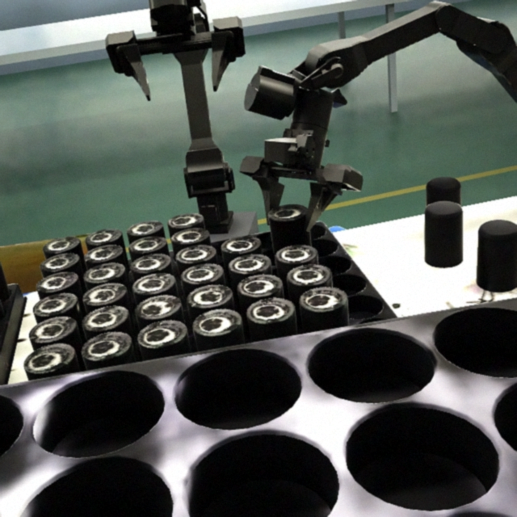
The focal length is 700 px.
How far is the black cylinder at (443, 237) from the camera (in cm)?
112.4
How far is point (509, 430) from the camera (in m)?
0.337
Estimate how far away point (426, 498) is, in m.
0.308
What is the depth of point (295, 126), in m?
1.043
